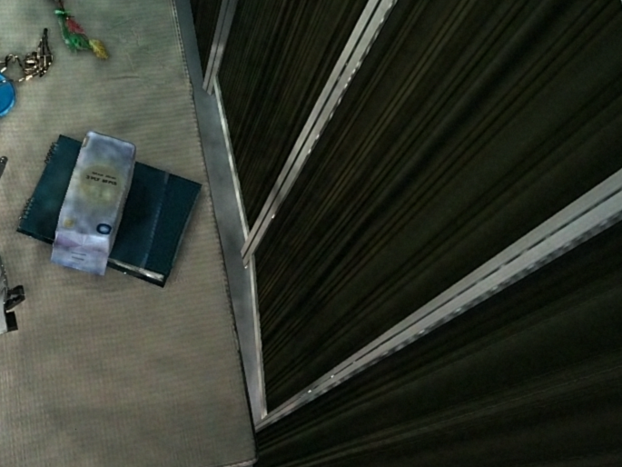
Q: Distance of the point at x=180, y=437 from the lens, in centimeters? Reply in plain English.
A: 138 cm, roughly.
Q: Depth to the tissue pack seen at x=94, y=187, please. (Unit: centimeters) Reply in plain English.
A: Close to 137 cm.
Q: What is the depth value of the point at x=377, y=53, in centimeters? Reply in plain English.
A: That's 127 cm.
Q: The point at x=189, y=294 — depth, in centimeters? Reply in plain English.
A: Roughly 148 cm.
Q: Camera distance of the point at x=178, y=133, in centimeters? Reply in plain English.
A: Estimated at 160 cm.
